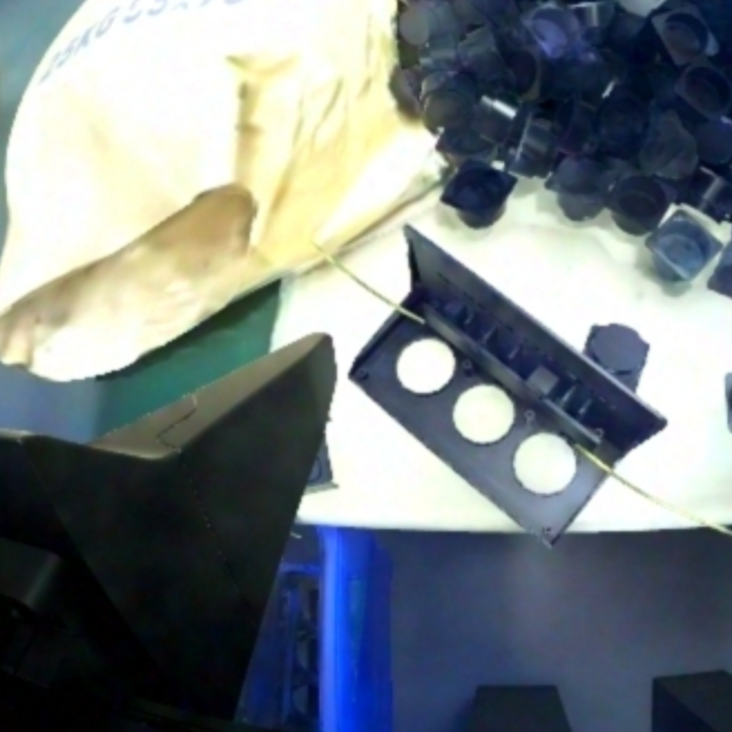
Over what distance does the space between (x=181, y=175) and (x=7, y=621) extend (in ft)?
1.001

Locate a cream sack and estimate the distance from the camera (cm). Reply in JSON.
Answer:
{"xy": [295, 79], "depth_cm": 31.5}

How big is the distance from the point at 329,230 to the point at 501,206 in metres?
0.121

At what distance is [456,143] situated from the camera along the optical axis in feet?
1.402

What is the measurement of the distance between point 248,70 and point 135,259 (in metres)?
0.225

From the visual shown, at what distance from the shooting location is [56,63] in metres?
0.365

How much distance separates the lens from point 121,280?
0.467 metres

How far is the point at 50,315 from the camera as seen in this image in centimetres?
46.1

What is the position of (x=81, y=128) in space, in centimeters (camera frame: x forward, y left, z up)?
(34.9, 20.7, 15.8)

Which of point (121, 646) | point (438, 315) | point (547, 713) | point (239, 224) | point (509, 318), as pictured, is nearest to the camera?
point (121, 646)

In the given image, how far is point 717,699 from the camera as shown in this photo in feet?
2.103

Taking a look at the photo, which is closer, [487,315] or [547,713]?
[487,315]

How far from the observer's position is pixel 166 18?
32.5cm

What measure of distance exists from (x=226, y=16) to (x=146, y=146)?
95mm

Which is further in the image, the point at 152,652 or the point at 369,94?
the point at 369,94

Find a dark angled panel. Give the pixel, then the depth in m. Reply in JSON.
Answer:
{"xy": [534, 380], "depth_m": 0.321}

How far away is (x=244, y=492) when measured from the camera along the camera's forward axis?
84 millimetres

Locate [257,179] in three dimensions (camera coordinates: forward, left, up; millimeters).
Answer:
(349, 72, 115)

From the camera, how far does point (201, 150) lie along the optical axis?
304mm
